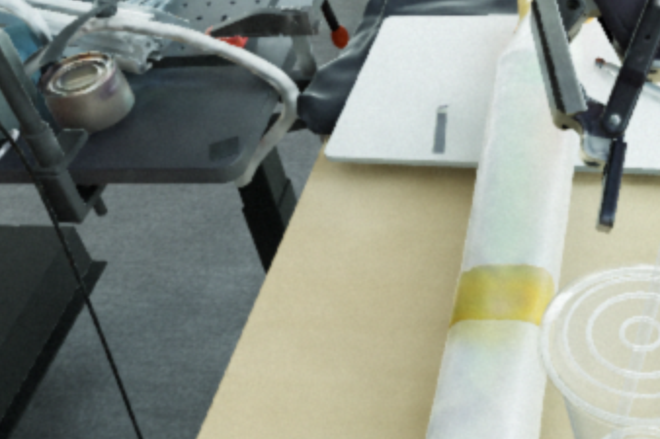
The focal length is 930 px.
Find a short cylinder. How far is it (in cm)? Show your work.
Pixel: (63, 84)
Opposite edges: (50, 111), (122, 75)
Apparent size = sqrt((122 - 50)**2 + (111 - 75)**2) = 80 px
Real size ~ 6.6 cm
Depth = focal length * real size / apparent size = 930 * 6.6 / 80 = 76.7 cm
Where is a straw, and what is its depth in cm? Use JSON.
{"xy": [645, 332], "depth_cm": 42.6}
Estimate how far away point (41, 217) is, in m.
1.962
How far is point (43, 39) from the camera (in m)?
0.827
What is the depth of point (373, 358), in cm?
60.6
